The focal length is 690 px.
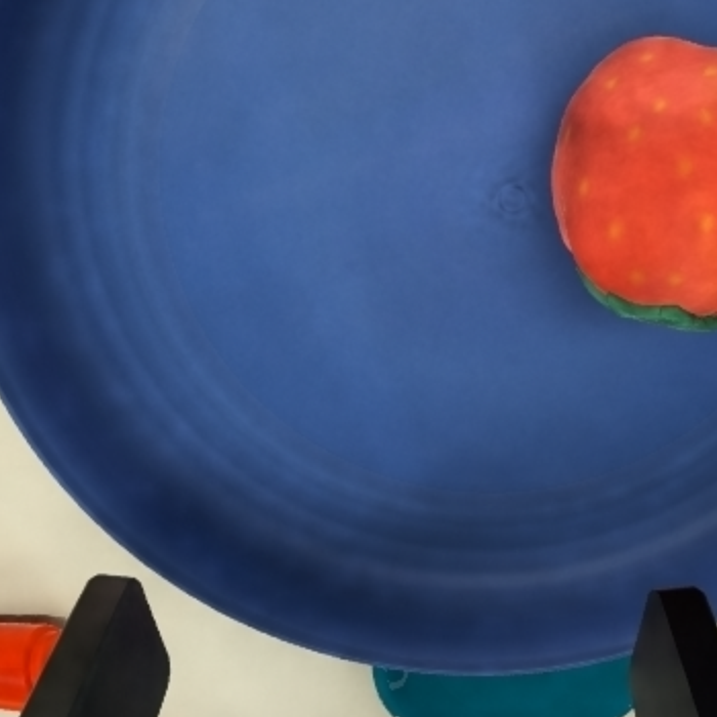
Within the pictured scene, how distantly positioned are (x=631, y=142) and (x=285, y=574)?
0.474ft

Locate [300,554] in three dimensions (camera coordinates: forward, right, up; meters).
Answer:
(0.193, -0.017, -0.056)

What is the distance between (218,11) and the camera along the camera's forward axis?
0.449 ft

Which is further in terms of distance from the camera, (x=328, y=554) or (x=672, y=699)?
(x=328, y=554)

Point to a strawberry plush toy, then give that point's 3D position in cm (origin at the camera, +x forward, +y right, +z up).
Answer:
[695,132], at (9.7, 5.3, 3.6)

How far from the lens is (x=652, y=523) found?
0.608 feet

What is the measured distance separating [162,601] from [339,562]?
0.078m

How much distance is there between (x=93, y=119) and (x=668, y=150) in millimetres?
125

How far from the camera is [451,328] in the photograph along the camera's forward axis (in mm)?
166

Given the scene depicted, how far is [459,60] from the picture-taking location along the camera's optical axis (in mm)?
137

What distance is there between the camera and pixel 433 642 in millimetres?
183

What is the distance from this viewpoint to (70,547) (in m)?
0.224

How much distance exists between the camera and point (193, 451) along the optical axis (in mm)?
185

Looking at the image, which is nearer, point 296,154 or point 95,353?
point 296,154

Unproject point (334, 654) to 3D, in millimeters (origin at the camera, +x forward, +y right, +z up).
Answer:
(179, -8, -81)

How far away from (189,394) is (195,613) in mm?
96

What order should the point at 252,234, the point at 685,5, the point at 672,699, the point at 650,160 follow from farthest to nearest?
1. the point at 252,234
2. the point at 685,5
3. the point at 650,160
4. the point at 672,699

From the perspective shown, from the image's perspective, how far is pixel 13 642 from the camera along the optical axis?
0.741ft
